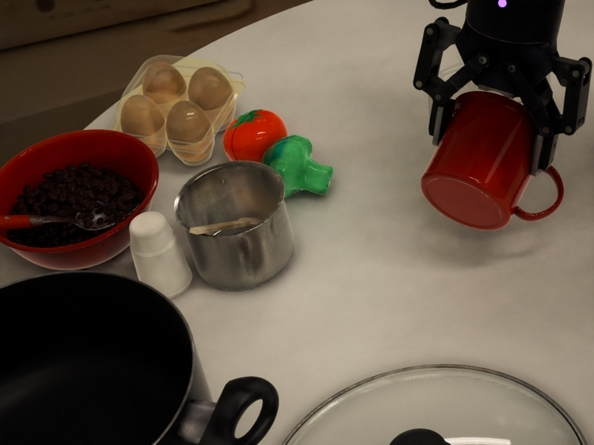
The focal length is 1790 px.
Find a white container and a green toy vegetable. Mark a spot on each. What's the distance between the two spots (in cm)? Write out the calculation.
White container: pixel (165, 270), depth ≈ 151.8 cm
Green toy vegetable: pixel (309, 176), depth ≈ 158.5 cm
Difference in the image plane ≈ 14.8 cm
Depth difference = 158.5 - 151.8 = 6.7 cm
Straight-line distance = sqrt(difference in the image plane^2 + depth difference^2) = sqrt(14.8^2 + 6.7^2) = 16.2 cm
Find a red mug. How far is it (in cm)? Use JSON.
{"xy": [497, 137], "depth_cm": 143.4}
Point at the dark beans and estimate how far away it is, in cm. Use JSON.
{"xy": [75, 194], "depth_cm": 162.7}
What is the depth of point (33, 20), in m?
2.187
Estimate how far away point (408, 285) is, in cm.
149.4
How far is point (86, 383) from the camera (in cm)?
147.4
